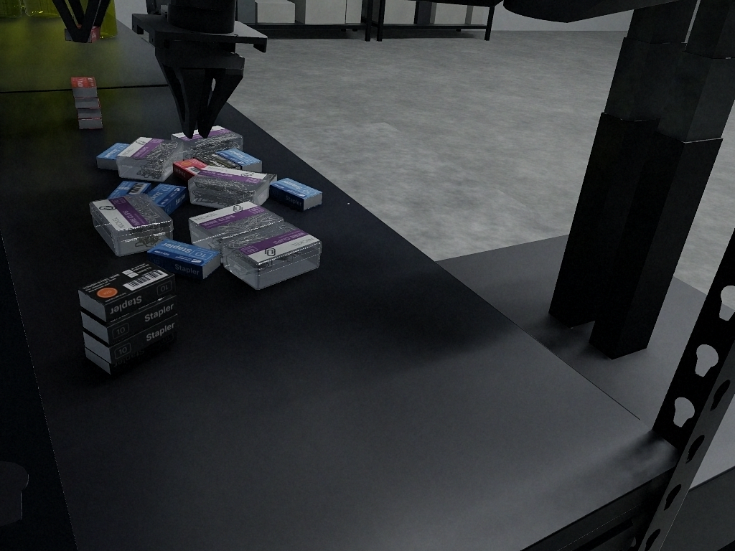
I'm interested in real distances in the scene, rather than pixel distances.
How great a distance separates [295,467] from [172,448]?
0.068 metres

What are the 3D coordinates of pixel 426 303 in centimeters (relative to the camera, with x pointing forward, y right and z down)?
(50.3, 4.7, 2.2)

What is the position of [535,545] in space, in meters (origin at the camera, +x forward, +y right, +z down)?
(0.317, 0.083, 0.134)

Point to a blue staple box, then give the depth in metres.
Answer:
[176, 253], 0.512 metres

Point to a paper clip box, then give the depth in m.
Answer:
(208,236), 0.526 m

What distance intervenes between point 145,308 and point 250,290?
112 mm

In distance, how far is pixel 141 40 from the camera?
4.310 feet

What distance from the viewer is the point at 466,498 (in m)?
0.336

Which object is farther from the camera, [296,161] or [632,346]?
[632,346]

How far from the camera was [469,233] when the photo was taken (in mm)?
1949

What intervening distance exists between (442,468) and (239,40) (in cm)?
40.0

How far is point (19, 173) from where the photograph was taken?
659 millimetres

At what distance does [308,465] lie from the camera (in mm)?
347

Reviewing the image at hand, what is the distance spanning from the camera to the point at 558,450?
0.373 m

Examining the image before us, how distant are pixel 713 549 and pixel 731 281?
795mm

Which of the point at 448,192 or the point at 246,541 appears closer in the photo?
the point at 246,541

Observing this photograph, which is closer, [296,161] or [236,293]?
[236,293]

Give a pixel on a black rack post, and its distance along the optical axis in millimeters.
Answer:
[716,329], 347 millimeters

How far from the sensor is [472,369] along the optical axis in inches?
17.06

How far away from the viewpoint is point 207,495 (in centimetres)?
32.4

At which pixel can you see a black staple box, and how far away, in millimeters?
(136,344), 395 millimeters
